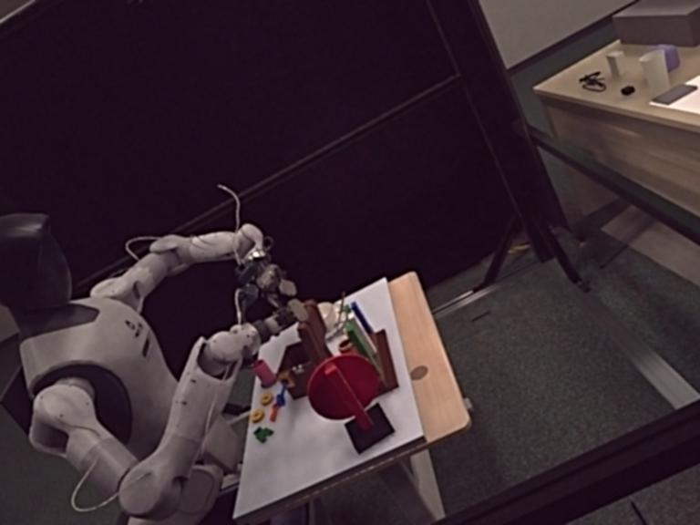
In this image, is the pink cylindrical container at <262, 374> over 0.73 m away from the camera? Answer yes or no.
Yes

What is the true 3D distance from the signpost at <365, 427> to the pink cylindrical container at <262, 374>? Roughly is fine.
0.5 m

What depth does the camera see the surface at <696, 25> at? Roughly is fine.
2.2 m

